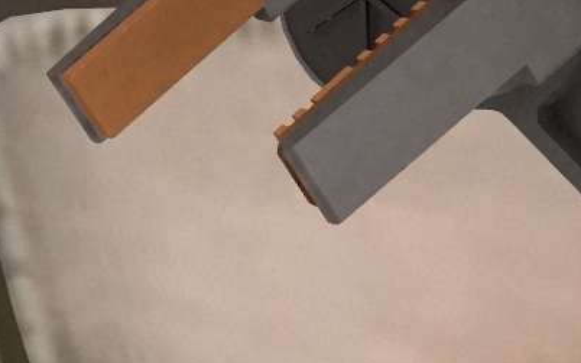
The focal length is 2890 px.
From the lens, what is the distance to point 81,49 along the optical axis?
499 millimetres

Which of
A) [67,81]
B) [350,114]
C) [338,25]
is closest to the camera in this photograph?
[350,114]

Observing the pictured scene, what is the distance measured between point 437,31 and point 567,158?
346 millimetres

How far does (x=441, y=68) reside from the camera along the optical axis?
440 mm

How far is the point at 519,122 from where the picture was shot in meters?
0.789

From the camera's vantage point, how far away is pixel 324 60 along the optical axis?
77.3 centimetres

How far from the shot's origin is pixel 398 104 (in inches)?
17.22

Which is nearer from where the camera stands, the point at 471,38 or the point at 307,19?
the point at 471,38

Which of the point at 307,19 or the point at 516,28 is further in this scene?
the point at 307,19

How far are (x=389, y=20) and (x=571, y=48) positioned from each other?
0.307 meters

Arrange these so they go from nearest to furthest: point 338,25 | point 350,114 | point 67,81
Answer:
point 350,114
point 67,81
point 338,25

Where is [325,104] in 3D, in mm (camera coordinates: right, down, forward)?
(5, -12, 436)

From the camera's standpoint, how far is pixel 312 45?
775 mm

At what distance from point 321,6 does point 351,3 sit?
11 mm

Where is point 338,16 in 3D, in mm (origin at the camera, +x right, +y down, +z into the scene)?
(13, -44, 767)

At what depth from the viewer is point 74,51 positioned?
0.500 metres

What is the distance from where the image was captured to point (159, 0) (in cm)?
50.1

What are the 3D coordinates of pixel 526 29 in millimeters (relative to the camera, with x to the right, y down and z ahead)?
(36, -23, 445)

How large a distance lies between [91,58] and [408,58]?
0.079m

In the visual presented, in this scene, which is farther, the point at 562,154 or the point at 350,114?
the point at 562,154

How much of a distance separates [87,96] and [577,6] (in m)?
0.093

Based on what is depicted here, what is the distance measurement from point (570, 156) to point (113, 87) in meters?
0.300

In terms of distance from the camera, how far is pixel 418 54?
1.434ft
